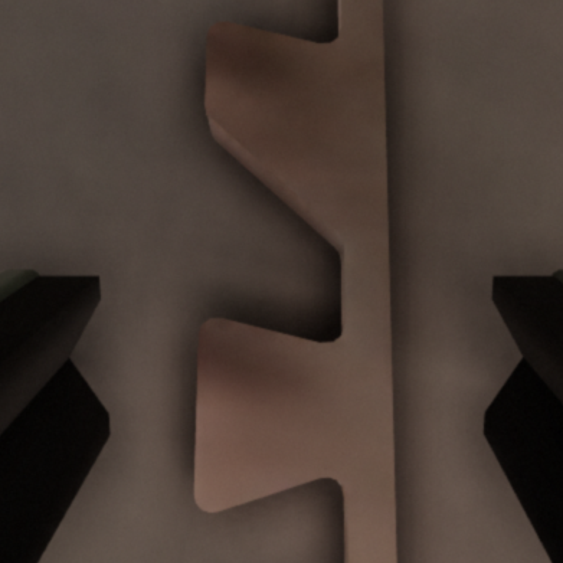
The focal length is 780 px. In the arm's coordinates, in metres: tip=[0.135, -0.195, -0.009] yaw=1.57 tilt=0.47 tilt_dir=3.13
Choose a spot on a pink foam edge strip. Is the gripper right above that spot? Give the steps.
Pink foam edge strip: pixel (331, 128)
Going straight down, the gripper lands at: (297, 356)
Error right in the image ≈ 0.005 m
Error up in the image ≈ 0.034 m
Image right, in the arm's axes = (cos(yaw), sin(yaw)) = (cos(1.57), sin(1.57)) = (0.001, 1.000)
Image up, in the arm's axes = (-sin(yaw), cos(yaw)) = (-1.000, 0.001)
Move = error right · image right + error up · image up = 0.005 · (0.001, 1.000) + 0.034 · (-1.000, 0.001) = (-0.034, 0.005) m
Target = tip + move = (0.135, -0.195) + (-0.034, 0.005) = (0.101, -0.190) m
Distance to move = √((-0.034)² + 0.005²) = 0.034 m
Lined up (within 0.02 m)? 0.034 ≥ 0.02, so no
